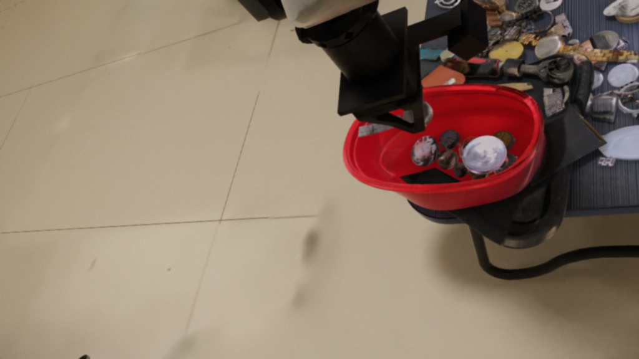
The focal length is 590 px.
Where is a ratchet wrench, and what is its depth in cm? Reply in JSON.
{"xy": [488, 68], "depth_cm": 67.6}
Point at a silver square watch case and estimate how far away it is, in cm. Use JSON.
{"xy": [608, 101], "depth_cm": 60.3}
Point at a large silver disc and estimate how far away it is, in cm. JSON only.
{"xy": [491, 158], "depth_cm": 60.5}
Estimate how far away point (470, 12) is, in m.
0.484
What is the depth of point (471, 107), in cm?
67.2
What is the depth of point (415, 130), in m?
0.594
